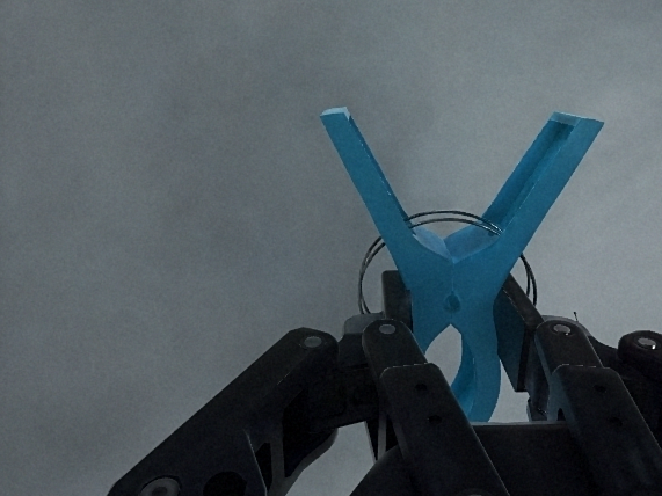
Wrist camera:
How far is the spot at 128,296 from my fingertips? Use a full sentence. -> The gap from the gripper tips to the spot at 128,296 is around 0.160 metres.
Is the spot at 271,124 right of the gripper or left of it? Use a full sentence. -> Horizontally, the spot at 271,124 is offset from the gripper to the left.
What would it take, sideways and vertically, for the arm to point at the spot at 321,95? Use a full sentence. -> The planar move that aligns the end effector with the spot at 321,95 is 0.046 metres to the left and 0.063 metres up.
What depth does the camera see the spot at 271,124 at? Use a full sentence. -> Along the camera's viewing axis, the spot at 271,124 is 0.236 metres out.
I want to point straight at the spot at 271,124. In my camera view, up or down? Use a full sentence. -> In my own camera frame, to point at the spot at 271,124 I have to go up.
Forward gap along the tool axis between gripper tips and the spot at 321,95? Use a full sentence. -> In the gripper's forward direction, the gap from the tips to the spot at 321,95 measures 0.083 metres.
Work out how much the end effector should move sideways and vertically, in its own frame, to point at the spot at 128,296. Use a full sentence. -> In the gripper's frame, pointing the fingers straight at the spot at 128,296 calls for a shift of 0.141 metres to the left and 0.032 metres down.
